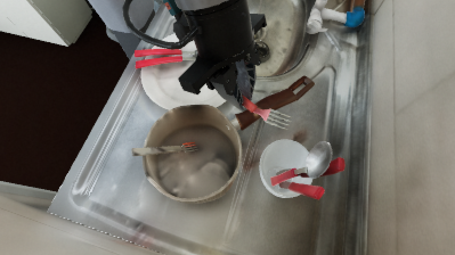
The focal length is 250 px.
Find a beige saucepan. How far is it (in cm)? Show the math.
Location: (208, 180)
Endpoints: (174, 199), (212, 105)
Apparent span = √((212 − 174)² + (199 − 105)²) = 101 px
Actual span ≈ 19.1 cm
Depth = focal length × actual span ÷ apparent span = 250 × 19.1 ÷ 101 = 47.3 cm
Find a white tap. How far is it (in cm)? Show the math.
Location: (323, 13)
Endpoints: (311, 9), (360, 23)
Apparent span = √((360 − 311)² + (23 − 9)²) = 51 px
Actual span ≈ 12.5 cm
Depth = focal length × actual span ÷ apparent span = 250 × 12.5 ÷ 51 = 61.3 cm
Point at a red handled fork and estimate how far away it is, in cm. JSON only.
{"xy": [252, 108], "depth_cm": 34.4}
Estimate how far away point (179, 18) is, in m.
0.30
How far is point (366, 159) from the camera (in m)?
0.46
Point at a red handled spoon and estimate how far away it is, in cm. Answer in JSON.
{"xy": [314, 170], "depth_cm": 35.0}
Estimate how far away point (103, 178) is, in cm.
50.2
